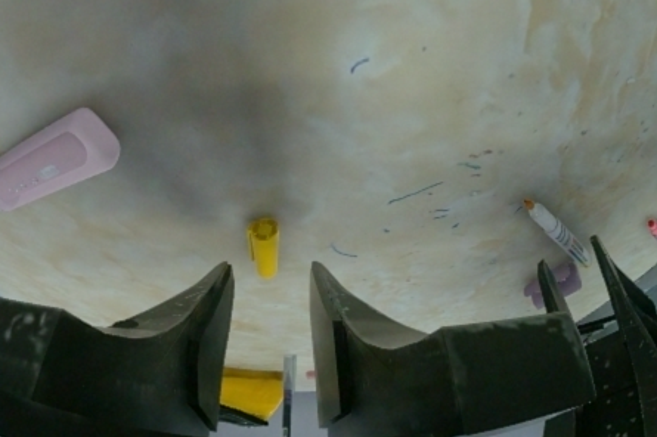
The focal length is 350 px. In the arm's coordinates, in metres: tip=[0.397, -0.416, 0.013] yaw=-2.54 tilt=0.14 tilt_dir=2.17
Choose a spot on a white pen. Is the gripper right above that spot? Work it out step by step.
White pen: pixel (583, 257)
Spot straight below the gripper: (271, 240)
Gap right in the picture ≈ 0.203 m
Gap up in the picture ≈ -0.029 m
Picture right, in the arm's axes = (cos(yaw), sin(yaw)) = (cos(-2.54), sin(-2.54)) = (-0.824, -0.566)
Picture up, in the arm's axes = (-sin(yaw), cos(yaw)) = (0.566, -0.824)
Move = gap right × picture right + gap up × picture up = 0.203 × (-0.824, -0.566) + (-0.029) × (0.566, -0.824) = (-0.184, -0.091) m
Target = tip + move = (0.397, -0.416) + (-0.184, -0.091) = (0.213, -0.507) m
Distance to move = √((-0.184)² + (-0.091)²) = 0.205 m
Lined up (within 0.02 m)? 0.205 ≥ 0.02, so no
